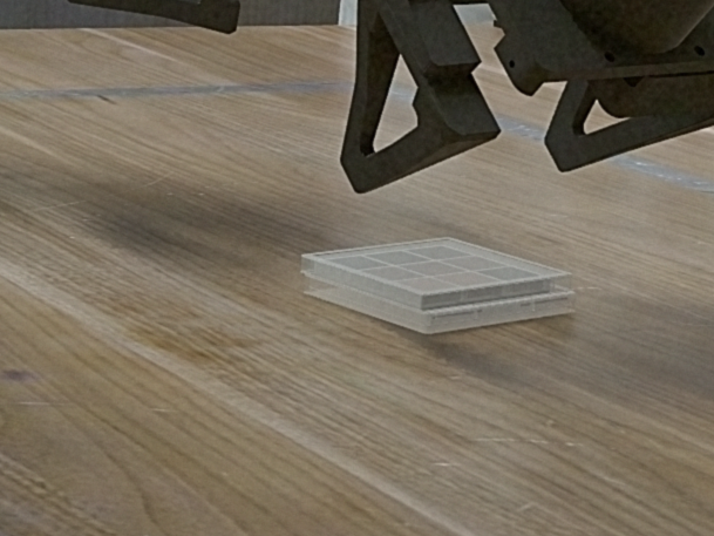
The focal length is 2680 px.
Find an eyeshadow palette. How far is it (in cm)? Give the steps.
Position in the image: (440, 287)
Endpoints: (320, 297), (567, 272)
Size in the image = √((567 - 320)² + (297 - 272)²) = 248 px
Real size ≈ 8.6 cm
Depth = focal length · real size / size in the image = 2680 · 8.6 / 248 = 92.9 cm
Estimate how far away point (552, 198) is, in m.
1.12
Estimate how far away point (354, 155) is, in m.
0.88
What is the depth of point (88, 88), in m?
1.33
